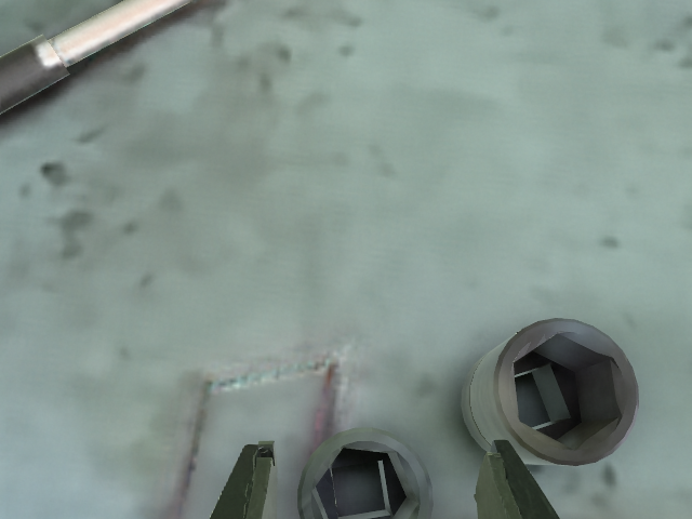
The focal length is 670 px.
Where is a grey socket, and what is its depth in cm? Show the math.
Pixel: (388, 450)
Edge pixels: (301, 473), (427, 473)
Apparent span = 427 - 301 = 126 px
Actual span ≈ 2.4 cm
Depth = focal length · actual span / apparent span = 670 · 2.4 / 126 = 12.8 cm
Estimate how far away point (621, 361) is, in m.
0.132
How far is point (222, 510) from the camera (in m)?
0.101
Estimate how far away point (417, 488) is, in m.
0.125
